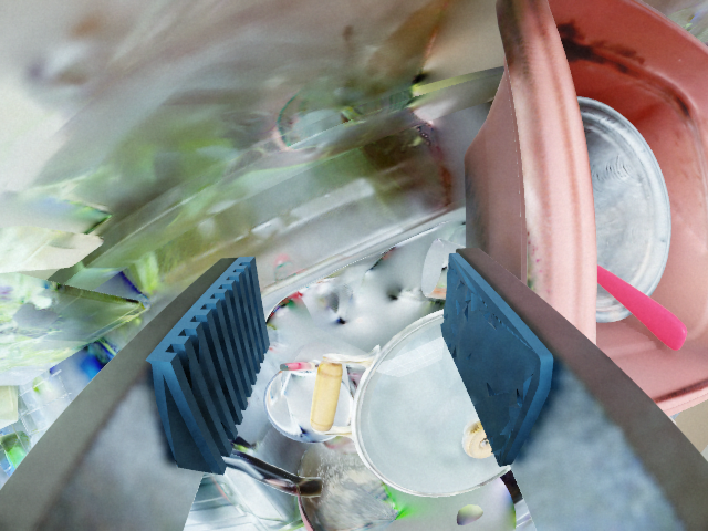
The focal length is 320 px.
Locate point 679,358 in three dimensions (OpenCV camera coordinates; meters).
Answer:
(0.180, 0.052, 0.105)

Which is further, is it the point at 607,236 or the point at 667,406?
the point at 607,236

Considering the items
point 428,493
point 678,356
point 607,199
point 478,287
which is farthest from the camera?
point 428,493

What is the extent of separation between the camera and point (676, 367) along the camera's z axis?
97mm

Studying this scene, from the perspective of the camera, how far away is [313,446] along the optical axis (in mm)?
321

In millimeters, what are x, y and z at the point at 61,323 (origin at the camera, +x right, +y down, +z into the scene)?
(-257, 51, 194)

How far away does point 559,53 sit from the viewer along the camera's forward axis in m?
0.079

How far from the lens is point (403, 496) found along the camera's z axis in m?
0.334

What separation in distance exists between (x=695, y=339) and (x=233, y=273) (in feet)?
0.883

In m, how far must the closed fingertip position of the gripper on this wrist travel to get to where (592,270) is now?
0.073

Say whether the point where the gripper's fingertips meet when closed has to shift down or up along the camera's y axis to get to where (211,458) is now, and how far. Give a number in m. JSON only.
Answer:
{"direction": "down", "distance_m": 0.021}

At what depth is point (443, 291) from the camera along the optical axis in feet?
1.125

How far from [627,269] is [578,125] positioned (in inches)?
7.07

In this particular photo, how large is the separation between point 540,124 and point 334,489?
0.407m

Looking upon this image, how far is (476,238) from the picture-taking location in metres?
0.240

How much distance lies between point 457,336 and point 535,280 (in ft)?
0.152

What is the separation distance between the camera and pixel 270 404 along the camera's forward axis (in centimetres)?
30.2

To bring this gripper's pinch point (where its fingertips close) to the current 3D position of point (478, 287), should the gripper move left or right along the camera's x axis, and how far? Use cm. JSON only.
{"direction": "right", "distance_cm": 2.3}

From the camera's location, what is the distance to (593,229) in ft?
0.257

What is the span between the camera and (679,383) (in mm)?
83

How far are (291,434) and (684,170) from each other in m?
0.436

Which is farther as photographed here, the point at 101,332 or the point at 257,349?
the point at 101,332

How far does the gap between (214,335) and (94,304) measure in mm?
246

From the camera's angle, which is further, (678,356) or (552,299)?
(678,356)

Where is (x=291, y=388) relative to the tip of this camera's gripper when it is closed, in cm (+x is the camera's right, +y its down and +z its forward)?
(-7.8, 14.7, 30.2)

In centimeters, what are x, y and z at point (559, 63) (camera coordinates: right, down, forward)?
(7.1, -7.0, 7.9)

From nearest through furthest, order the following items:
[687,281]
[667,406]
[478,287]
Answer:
[478,287], [667,406], [687,281]
